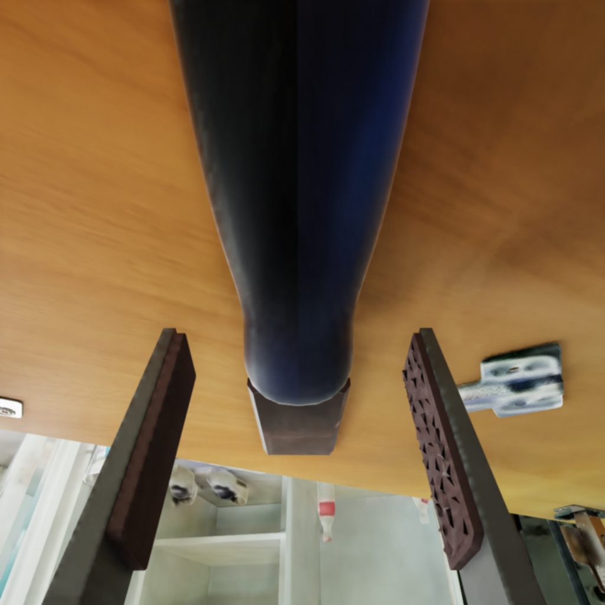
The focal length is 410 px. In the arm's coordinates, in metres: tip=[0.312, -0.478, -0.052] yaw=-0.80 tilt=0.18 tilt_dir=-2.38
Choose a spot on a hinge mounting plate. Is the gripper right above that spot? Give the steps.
Hinge mounting plate: at (528, 381)
Spot straight below the gripper: (298, 305)
Error right in the picture ≈ 0.093 m
Error up in the picture ≈ -0.045 m
Picture right, in the arm's axes = (cos(yaw), sin(yaw)) = (cos(-0.80), sin(-0.80)) = (0.697, -0.717)
Picture up, in the arm's axes = (-sin(yaw), cos(yaw)) = (0.717, 0.697)
Move = error right * picture right + error up * picture up = 0.093 * (0.697, -0.717) + (-0.045) * (0.717, 0.697) = (0.033, -0.098) m
Goal = tip + move = (0.312, -0.478) + (0.033, -0.098) = (0.345, -0.576) m
Distance to move = sqrt(0.033^2 + (-0.098)^2) = 0.103 m
Lined up (within 0.02 m)? 0.103 >= 0.02, so no
